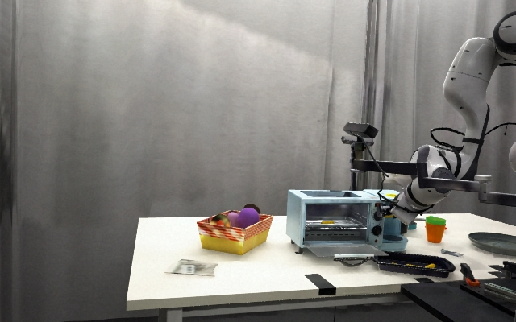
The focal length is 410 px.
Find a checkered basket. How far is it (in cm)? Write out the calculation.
Position in the image: (257, 231)
Opposite edges: (201, 244), (272, 220)
Size in the image = sqrt((272 - 201)^2 + (244 - 220)^2) = 75 px
Physical size ≈ 29.1 cm
Distance from the camera = focal length * physical size / size in the image = 410 * 29.1 / 75 = 159.1 cm
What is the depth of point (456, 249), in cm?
159.8
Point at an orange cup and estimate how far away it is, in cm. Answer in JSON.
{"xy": [434, 230], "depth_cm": 165.4}
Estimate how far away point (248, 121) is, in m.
2.482
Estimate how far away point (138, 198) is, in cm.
234.3
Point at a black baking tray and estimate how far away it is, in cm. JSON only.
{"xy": [442, 267], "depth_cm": 135.2}
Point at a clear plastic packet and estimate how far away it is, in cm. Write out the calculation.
Position in the image: (189, 265)
Opposite edges: (169, 265), (213, 268)
Size in the image = sqrt((213 - 169)^2 + (268 - 265)^2) = 44 px
Physical size ≈ 13.7 cm
Distance from the camera = focal length * physical size / size in the image = 410 * 13.7 / 44 = 127.7 cm
